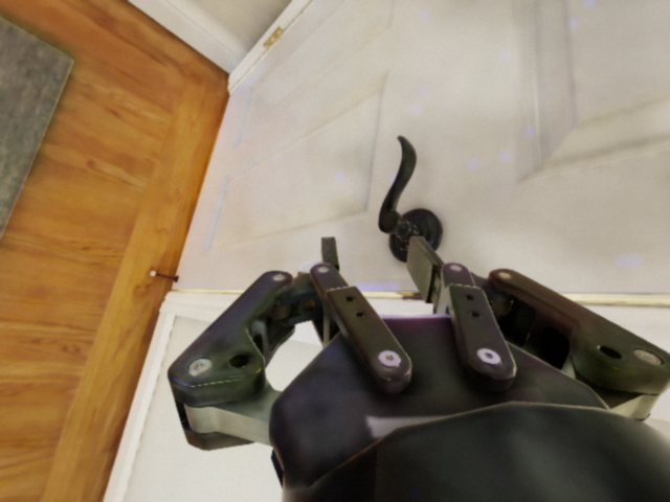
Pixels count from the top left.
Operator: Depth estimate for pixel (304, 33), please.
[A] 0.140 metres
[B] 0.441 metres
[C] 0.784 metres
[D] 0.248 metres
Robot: C
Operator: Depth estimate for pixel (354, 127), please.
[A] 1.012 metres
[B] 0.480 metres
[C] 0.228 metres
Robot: B
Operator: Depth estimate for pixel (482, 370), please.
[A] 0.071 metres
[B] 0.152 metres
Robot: A
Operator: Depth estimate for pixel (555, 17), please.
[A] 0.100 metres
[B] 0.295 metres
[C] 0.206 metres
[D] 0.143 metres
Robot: B
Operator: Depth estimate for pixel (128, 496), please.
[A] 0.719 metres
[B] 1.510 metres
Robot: A
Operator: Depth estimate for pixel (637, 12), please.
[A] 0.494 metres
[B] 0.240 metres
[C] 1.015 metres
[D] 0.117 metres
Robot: B
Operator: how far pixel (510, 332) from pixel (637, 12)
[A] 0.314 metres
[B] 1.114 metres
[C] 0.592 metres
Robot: A
